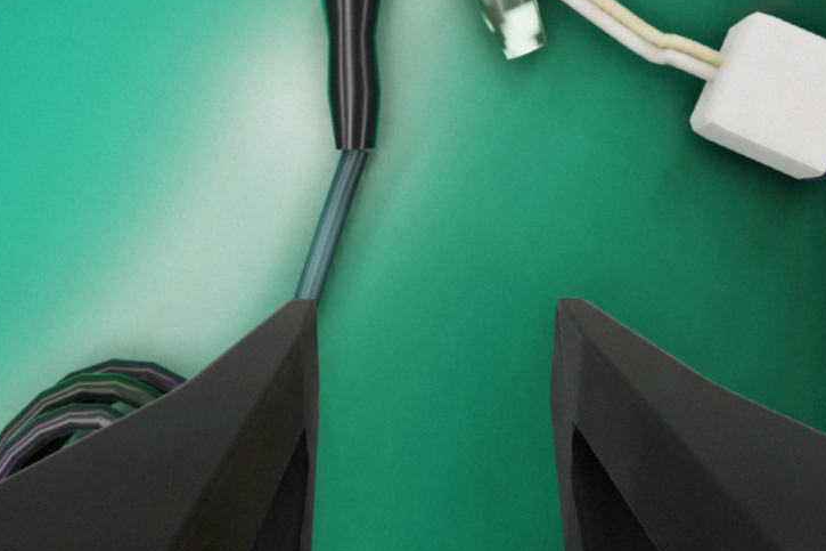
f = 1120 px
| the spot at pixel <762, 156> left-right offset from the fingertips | right 4.9cm |
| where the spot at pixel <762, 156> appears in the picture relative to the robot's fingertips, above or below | above |
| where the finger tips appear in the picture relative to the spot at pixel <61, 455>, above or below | above |
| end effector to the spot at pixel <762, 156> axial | 4.5cm |
